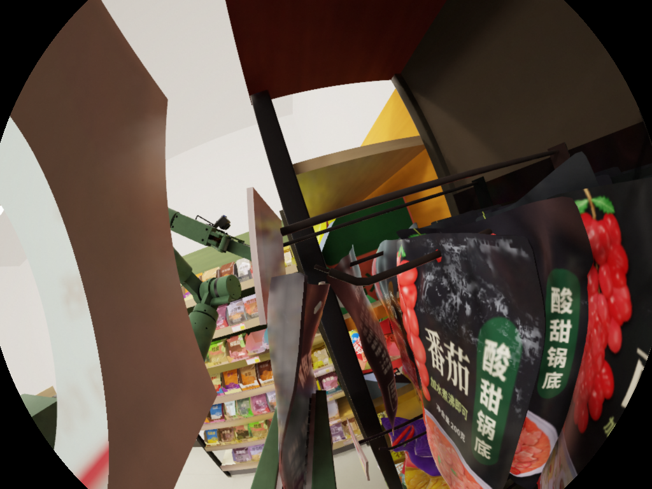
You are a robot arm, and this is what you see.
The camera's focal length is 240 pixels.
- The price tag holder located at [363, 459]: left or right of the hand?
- Right
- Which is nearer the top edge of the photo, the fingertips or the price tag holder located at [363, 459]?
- The fingertips
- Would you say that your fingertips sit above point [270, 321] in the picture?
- No
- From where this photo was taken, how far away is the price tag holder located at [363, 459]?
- 19.8 centimeters
